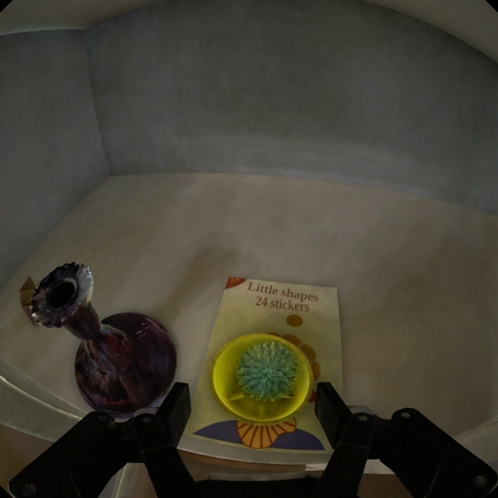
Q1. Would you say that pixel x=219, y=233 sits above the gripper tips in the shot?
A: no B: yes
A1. B

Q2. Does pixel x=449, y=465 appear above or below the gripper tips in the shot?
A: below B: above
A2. A

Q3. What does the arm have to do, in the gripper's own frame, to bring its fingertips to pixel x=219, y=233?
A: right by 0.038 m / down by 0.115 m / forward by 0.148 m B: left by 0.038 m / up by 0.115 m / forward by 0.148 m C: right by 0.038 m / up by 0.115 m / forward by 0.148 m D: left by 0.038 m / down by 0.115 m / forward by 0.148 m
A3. B

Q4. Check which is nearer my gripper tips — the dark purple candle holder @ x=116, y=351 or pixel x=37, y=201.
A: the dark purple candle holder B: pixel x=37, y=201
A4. A

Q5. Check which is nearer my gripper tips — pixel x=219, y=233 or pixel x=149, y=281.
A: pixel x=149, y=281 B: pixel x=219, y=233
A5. A

